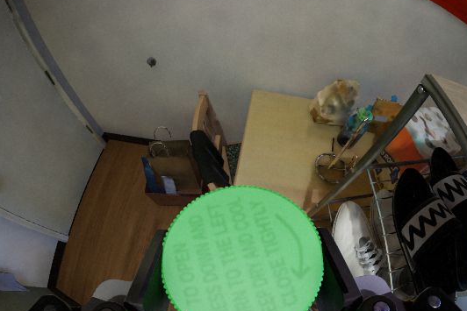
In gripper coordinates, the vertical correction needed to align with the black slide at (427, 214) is 93 millimetres down.
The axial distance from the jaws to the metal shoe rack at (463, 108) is 64 millimetres.
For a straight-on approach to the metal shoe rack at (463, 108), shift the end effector 237 millimetres right and 70 millimetres up.
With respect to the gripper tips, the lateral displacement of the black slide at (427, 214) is 287 millimetres right.
